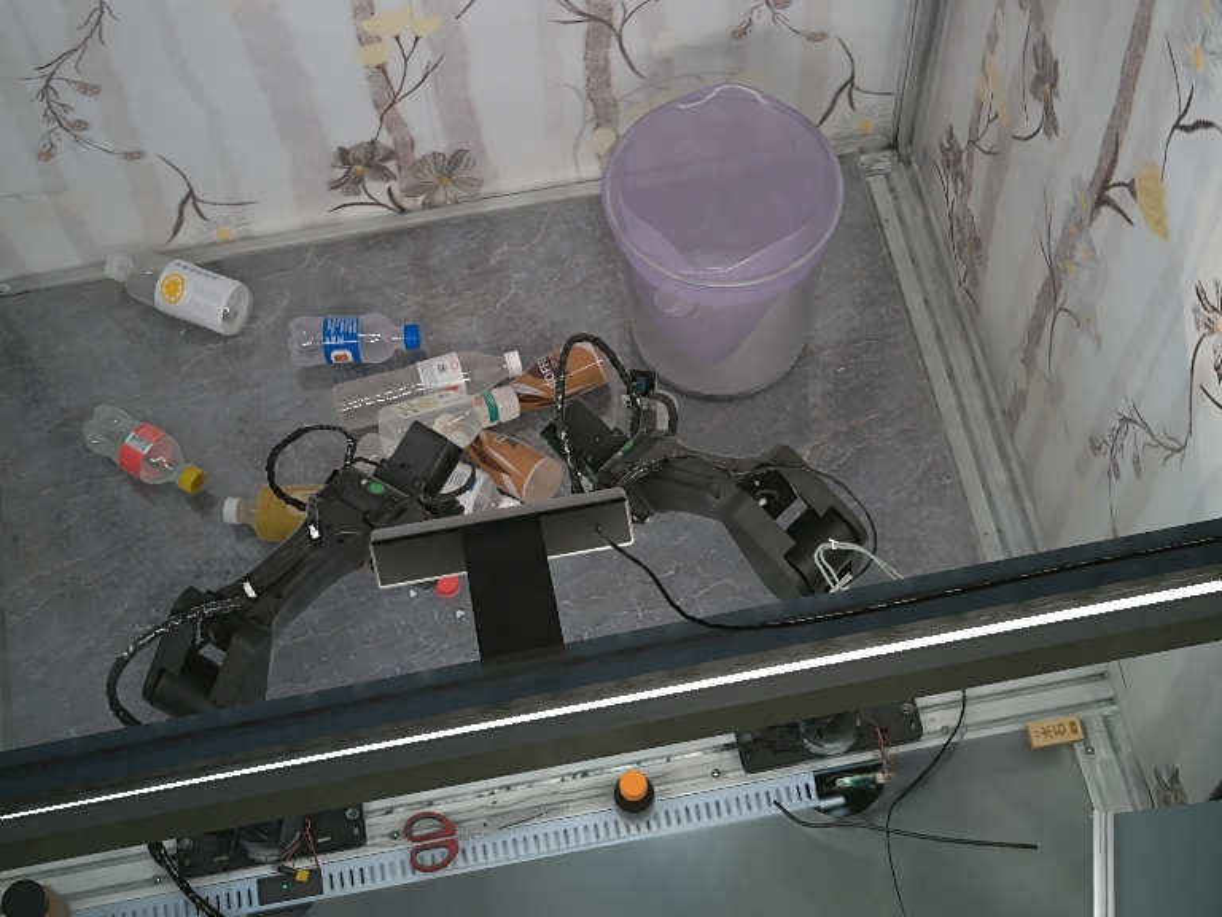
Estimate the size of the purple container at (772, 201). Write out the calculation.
Physical size: about 26.2 cm
Opposite edges: (622, 248), (830, 144)
Size in the image = sqrt((830 - 622)^2 + (248 - 144)^2) = 233 px
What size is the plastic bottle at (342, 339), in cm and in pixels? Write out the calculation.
Physical size: about 13.8 cm
Opposite edges: (288, 341), (404, 338)
Size in the image = sqrt((404 - 288)^2 + (341 - 338)^2) = 116 px
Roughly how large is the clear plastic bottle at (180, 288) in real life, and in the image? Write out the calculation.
Physical size: about 17.1 cm
Opposite edges: (119, 265), (249, 315)
Size in the image = sqrt((249 - 119)^2 + (315 - 265)^2) = 139 px
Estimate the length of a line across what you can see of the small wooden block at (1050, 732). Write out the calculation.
Physical size: about 5.8 cm
Opposite edges: (1029, 737), (1081, 727)
Size in the image = sqrt((1081 - 1029)^2 + (737 - 727)^2) = 53 px
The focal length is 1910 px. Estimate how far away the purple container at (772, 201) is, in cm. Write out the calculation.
Distance = focal length * physical size / size in the image = 1910 * 26.2 / 233 = 214.8 cm
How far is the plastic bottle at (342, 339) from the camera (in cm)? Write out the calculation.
Distance = focal length * physical size / size in the image = 1910 * 13.8 / 116 = 227.2 cm
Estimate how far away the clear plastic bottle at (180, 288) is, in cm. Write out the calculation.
Distance = focal length * physical size / size in the image = 1910 * 17.1 / 139 = 235.0 cm
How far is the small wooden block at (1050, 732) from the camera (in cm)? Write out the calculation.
Distance = focal length * physical size / size in the image = 1910 * 5.8 / 53 = 209.0 cm
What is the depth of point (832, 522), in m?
1.751
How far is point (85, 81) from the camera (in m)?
2.150
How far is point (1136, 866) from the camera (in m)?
1.635
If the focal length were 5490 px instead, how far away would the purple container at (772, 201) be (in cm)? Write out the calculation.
Distance = focal length * physical size / size in the image = 5490 * 26.2 / 233 = 617.3 cm
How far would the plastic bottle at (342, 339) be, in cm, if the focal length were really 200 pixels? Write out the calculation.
Distance = focal length * physical size / size in the image = 200 * 13.8 / 116 = 23.8 cm
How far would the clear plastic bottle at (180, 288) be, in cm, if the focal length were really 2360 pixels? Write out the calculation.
Distance = focal length * physical size / size in the image = 2360 * 17.1 / 139 = 290.3 cm
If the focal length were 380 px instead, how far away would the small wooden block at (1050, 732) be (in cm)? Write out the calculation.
Distance = focal length * physical size / size in the image = 380 * 5.8 / 53 = 41.6 cm
